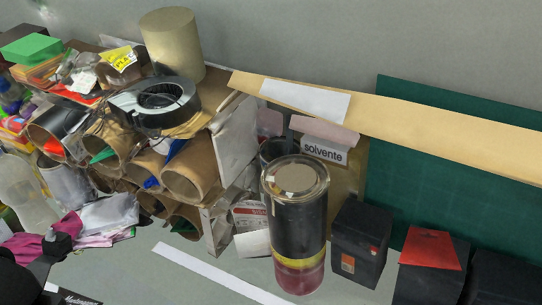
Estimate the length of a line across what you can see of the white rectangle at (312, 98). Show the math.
Real size ≈ 14.2 cm
Opposite edges: (263, 82), (347, 110)
Apparent size = √((347 − 263)² + (110 − 82)²) = 89 px
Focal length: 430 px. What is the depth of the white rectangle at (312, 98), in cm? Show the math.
Depth = focal length × real size ÷ apparent size = 430 × 14.2 ÷ 89 = 68.6 cm
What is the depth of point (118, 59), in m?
0.674
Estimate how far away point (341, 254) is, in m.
0.782
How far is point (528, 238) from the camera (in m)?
0.692
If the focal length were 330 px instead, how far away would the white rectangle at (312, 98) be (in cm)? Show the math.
Depth = focal length × real size ÷ apparent size = 330 × 14.2 ÷ 89 = 52.7 cm
